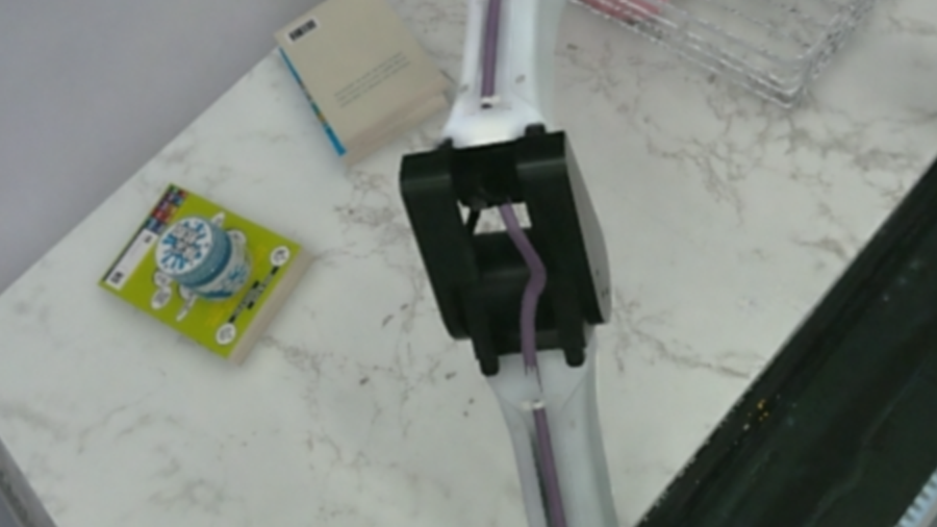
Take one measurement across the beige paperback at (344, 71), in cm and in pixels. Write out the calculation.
True size ≈ 12.9 cm
Opposite edges: (310, 94), (408, 30)
Apparent size = √((408 − 310)² + (94 − 30)²) = 117 px
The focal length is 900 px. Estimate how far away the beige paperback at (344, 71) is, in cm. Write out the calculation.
Distance = focal length × true size / apparent size = 900 × 12.9 / 117 = 99.2 cm
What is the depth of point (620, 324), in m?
0.819
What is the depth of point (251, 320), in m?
0.876
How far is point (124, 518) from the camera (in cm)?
83.3
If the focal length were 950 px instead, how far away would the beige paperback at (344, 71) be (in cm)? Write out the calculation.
Distance = focal length × true size / apparent size = 950 × 12.9 / 117 = 104.7 cm
